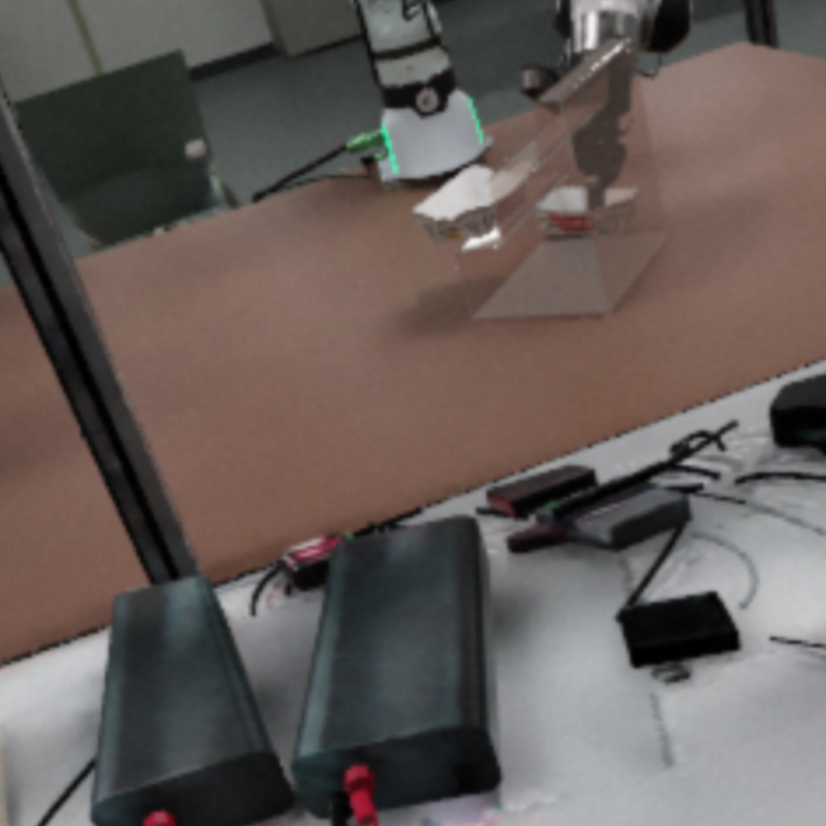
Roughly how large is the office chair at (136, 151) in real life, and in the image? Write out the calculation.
Actual size ≈ 38.7 cm
Edge pixels: (49, 179), (206, 129)
Size in pixels = sqrt((206 - 49)^2 + (179 - 129)^2) = 165 px
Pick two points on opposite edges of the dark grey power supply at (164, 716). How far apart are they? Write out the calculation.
Actual size ≈ 10.2 cm
Edge pixels: (98, 737), (251, 689)
Size in pixels = sqrt((251 - 98)^2 + (737 - 689)^2) = 160 px
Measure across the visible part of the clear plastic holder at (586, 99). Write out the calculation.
Actual size ≈ 23.6 cm
Edge pixels: (535, 101), (575, 314)
Size in pixels = sqrt((575 - 535)^2 + (314 - 101)^2) = 217 px
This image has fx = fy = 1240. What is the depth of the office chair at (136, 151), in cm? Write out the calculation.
Distance from the camera = focal length * actual size / size in pixels = 1240 * 38.7 / 165 = 290.8 cm
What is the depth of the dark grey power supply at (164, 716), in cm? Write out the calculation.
Distance from the camera = focal length * actual size / size in pixels = 1240 * 10.2 / 160 = 79.0 cm
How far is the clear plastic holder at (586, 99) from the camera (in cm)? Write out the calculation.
Distance from the camera = focal length * actual size / size in pixels = 1240 * 23.6 / 217 = 134.9 cm
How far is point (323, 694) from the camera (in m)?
0.786
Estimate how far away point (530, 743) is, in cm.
78.1
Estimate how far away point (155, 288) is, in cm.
181.3
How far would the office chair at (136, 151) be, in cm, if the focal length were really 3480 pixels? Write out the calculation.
Distance from the camera = focal length * actual size / size in pixels = 3480 * 38.7 / 165 = 816.2 cm
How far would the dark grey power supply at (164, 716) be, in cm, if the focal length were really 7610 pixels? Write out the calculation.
Distance from the camera = focal length * actual size / size in pixels = 7610 * 10.2 / 160 = 485.1 cm
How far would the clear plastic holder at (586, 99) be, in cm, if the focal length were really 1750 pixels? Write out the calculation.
Distance from the camera = focal length * actual size / size in pixels = 1750 * 23.6 / 217 = 190.3 cm
